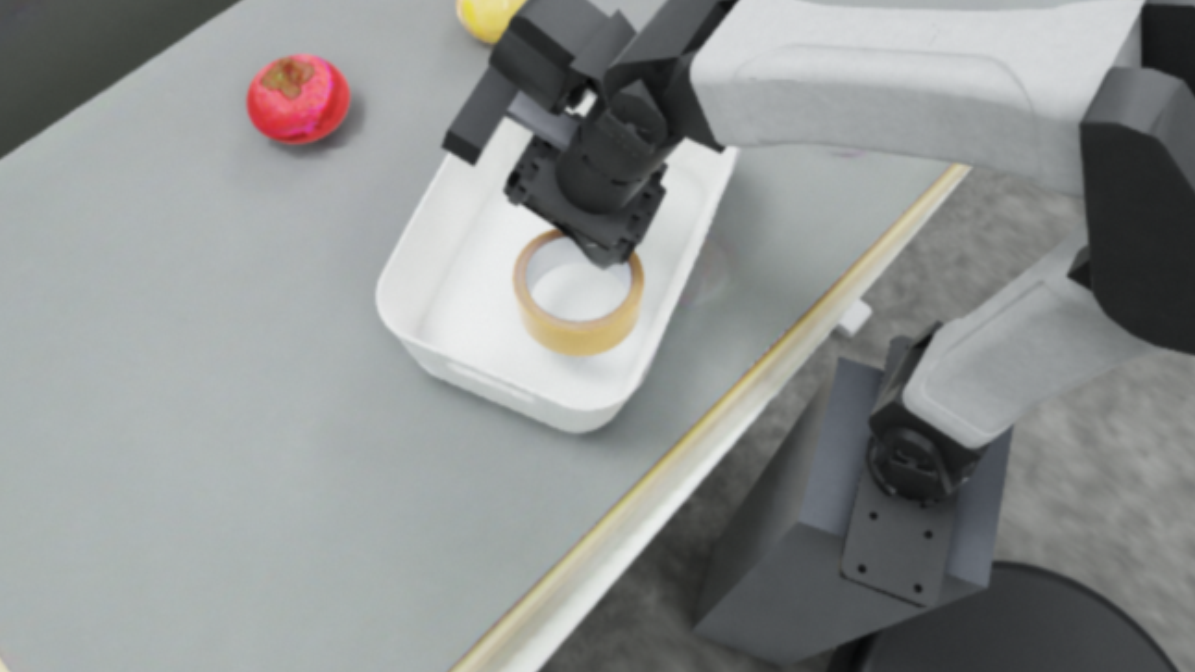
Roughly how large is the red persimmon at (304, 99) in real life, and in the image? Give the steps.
Actual size ≈ 8.7 cm
Opposite edges: (246, 99), (349, 99)
Size in pixels = 349 − 246 = 103 px
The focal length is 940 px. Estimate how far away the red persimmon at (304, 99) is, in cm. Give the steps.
Depth = focal length × actual size ÷ size in pixels = 940 × 8.7 ÷ 103 = 79.4 cm
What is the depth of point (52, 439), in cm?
73.4
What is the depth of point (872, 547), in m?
0.679
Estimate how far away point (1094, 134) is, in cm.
32.3
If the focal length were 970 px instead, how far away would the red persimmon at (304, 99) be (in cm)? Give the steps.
Depth = focal length × actual size ÷ size in pixels = 970 × 8.7 ÷ 103 = 81.9 cm
